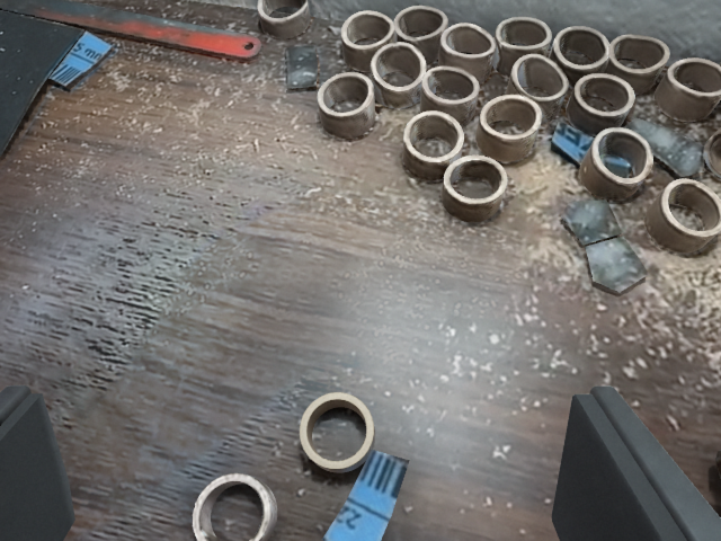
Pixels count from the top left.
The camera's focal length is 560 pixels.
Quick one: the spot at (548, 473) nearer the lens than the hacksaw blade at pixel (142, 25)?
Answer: Yes
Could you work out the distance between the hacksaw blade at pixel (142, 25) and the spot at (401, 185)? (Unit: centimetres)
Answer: ~13.3 centimeters
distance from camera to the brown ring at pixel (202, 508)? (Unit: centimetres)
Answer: Around 14.8 centimeters.
